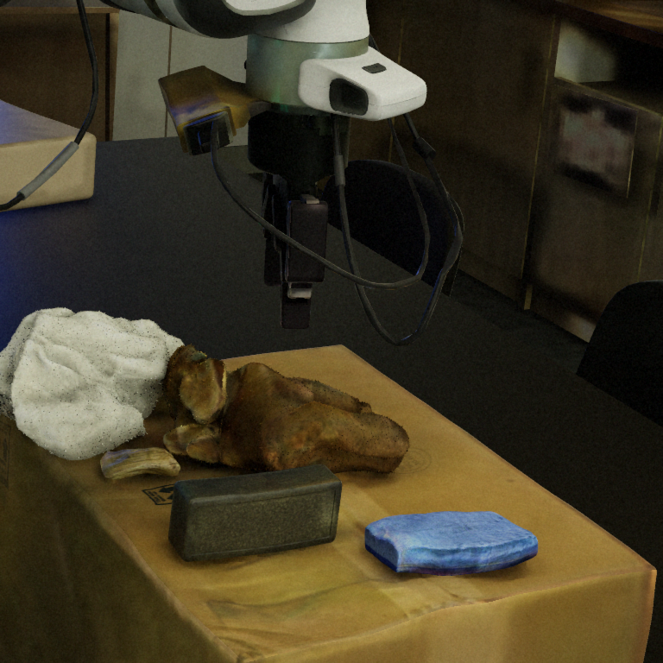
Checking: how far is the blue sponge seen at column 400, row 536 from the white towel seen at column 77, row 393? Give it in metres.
0.30 metres
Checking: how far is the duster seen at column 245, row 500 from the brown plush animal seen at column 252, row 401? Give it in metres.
0.16 metres
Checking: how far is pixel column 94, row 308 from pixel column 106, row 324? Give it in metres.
0.99 metres
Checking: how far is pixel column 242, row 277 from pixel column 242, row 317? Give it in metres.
0.17 metres
